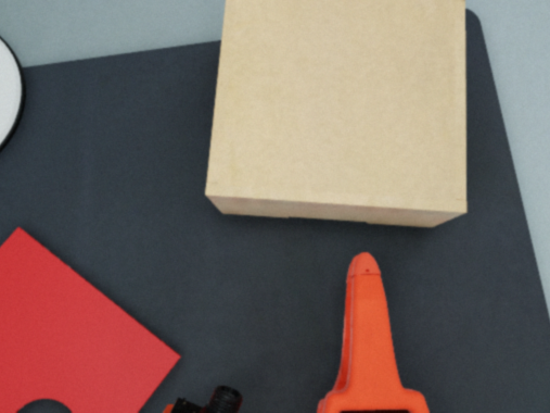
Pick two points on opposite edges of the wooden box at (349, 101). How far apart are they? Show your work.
Physical size ~ 12.3 cm
Endpoints: (215, 92), (466, 109)
Apparent size = sqrt((466 - 215)**2 + (109 - 92)**2) = 252 px
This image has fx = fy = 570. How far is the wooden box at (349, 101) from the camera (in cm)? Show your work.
Distance = focal length * physical size / apparent size = 570 * 12.3 / 252 = 27.8 cm
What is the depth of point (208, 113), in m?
0.347
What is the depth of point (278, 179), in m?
0.269
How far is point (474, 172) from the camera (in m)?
0.346
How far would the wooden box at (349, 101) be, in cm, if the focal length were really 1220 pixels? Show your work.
Distance = focal length * physical size / apparent size = 1220 * 12.3 / 252 = 59.5 cm
